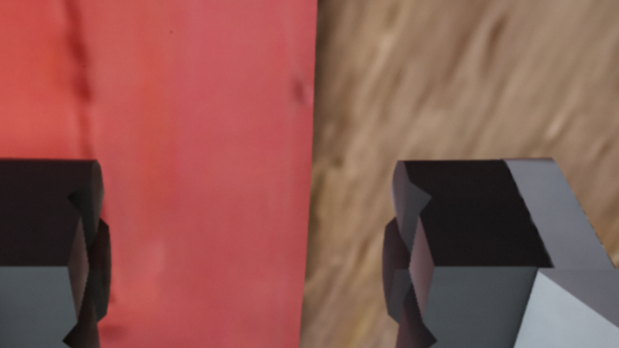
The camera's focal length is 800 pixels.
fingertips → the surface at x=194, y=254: 1 inch
